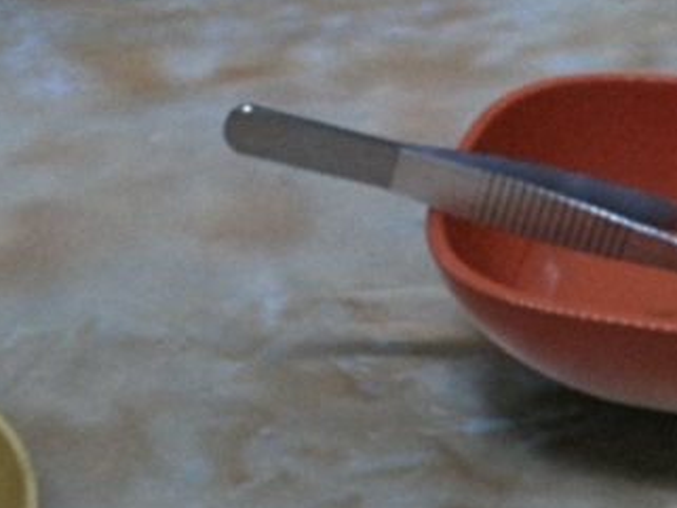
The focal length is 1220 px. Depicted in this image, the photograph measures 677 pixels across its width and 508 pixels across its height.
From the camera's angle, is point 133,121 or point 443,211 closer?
point 443,211

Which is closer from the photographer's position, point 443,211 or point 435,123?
point 443,211

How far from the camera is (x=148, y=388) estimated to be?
261 mm

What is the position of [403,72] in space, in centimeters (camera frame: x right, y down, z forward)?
(2.0, -5.6, 37.2)

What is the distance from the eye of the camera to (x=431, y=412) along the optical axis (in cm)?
24.7

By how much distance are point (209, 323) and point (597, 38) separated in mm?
172

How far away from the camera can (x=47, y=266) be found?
0.303 meters

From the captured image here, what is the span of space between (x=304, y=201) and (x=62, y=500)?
0.109 meters

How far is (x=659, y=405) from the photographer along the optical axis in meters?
0.233

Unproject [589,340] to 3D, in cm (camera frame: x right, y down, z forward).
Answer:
(4.3, 1.5, 20.9)

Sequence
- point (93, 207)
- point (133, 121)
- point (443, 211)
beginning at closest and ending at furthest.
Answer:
point (443, 211), point (93, 207), point (133, 121)

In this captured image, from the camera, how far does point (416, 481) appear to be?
0.760 feet

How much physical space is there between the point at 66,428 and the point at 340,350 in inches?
2.32

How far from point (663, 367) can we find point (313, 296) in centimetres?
9.6

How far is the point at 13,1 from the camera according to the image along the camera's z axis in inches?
17.80

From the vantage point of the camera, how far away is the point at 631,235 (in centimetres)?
23.2

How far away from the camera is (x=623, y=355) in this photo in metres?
0.209

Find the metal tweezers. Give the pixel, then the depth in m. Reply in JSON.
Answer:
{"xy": [564, 207], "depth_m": 0.232}
